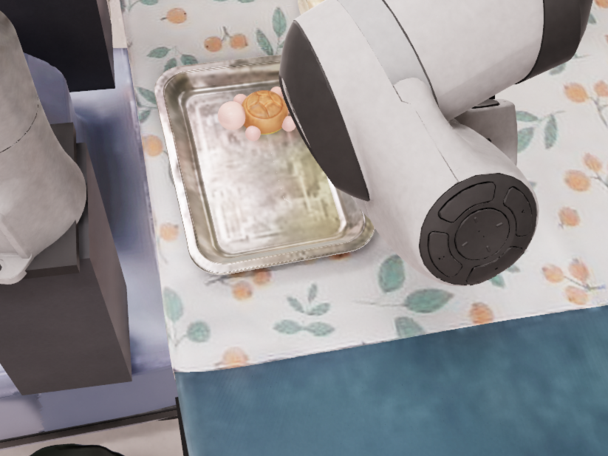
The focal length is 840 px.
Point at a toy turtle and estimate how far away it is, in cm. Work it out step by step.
Position in the image: (255, 108)
Edges: (249, 94), (260, 135)
Span in pixels = sqrt((260 - 249)**2 + (135 - 94)**2) = 42 px
True span ~ 4.7 cm
Depth = focal length * true span / span in pixels = 840 * 4.7 / 42 = 94.0 cm
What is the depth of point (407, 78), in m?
0.44
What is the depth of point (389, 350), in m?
0.77
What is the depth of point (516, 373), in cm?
76.9
